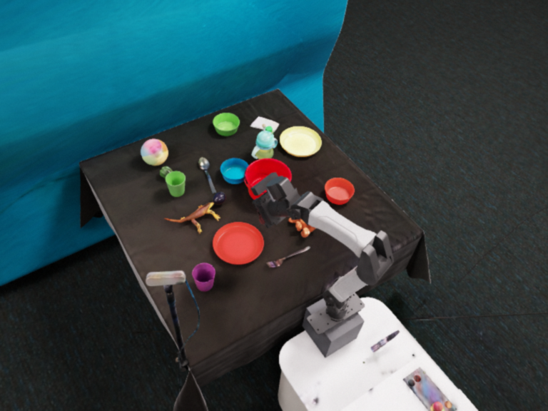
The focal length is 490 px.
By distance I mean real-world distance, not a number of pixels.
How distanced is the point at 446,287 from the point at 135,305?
4.839 feet

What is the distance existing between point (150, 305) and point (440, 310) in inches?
53.08

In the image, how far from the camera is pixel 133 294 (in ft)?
7.43

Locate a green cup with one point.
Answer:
[179, 178]

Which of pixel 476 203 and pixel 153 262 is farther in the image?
pixel 476 203

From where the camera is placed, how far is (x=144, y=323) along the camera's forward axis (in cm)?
217.8

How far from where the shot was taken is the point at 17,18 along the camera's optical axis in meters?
1.45

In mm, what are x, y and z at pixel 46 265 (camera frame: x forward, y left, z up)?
(2221, 1027, -269)

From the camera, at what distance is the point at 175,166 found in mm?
2019

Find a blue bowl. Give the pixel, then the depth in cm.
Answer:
[233,168], 202.8 cm

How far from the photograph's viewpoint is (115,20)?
5.330 feet

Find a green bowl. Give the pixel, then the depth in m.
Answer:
(228, 123), 2.198 m

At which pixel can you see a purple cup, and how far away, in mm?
[205,270], 1670 mm

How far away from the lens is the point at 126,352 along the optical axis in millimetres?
2091

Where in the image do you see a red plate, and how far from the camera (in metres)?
[249, 241], 1.806 metres

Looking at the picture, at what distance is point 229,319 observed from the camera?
161.4 centimetres

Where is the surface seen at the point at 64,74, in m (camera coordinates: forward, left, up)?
(1.653, 0.705, 0.441)

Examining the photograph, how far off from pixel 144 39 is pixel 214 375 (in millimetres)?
1205

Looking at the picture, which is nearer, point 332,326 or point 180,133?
point 332,326

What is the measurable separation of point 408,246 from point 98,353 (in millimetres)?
1360

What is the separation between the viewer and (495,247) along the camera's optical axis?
255.6 cm

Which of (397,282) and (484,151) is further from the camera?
(484,151)

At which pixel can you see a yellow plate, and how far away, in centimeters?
(306, 136), 217.4 centimeters
